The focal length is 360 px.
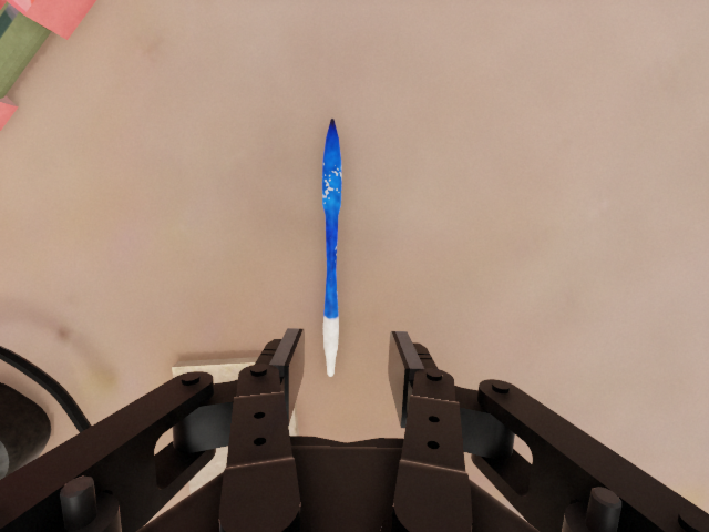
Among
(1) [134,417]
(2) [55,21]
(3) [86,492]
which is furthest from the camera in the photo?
(2) [55,21]

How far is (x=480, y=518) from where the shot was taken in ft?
0.21

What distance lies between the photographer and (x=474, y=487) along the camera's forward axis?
0.235 ft

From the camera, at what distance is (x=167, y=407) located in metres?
0.09

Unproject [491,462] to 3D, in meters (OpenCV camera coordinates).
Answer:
(0.039, 0.057, 0.104)

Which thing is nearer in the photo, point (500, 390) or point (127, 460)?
point (127, 460)

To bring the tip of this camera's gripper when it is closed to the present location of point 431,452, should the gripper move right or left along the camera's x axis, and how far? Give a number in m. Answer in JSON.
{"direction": "right", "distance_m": 0.019}

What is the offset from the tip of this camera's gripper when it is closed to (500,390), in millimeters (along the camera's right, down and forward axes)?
(45, -2, -48)

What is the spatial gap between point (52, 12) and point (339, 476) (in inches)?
9.56

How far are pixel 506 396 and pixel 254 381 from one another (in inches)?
2.86

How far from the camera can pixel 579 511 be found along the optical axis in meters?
0.07

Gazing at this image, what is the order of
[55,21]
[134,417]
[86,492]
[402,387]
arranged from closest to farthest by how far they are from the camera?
[86,492] < [134,417] < [402,387] < [55,21]

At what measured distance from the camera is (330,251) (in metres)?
0.21

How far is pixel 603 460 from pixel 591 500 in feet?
0.04

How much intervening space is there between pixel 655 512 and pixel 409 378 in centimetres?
6.6

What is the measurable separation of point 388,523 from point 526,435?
1.84 inches

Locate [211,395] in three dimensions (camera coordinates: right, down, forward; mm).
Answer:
(-41, 37, 104)

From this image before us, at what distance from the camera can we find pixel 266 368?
110 millimetres

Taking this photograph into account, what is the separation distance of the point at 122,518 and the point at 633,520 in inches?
4.07

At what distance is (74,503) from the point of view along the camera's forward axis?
0.07 m

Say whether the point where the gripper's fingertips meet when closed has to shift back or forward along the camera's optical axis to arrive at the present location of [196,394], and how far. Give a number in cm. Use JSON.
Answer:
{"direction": "back", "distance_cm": 5.3}

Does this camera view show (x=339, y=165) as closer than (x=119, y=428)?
No

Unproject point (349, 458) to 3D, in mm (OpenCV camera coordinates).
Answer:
(-1, 41, 78)

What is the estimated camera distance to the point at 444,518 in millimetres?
54

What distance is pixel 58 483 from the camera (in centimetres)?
6.7

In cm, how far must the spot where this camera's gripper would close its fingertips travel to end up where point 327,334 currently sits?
6.3

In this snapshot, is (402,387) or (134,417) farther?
(402,387)
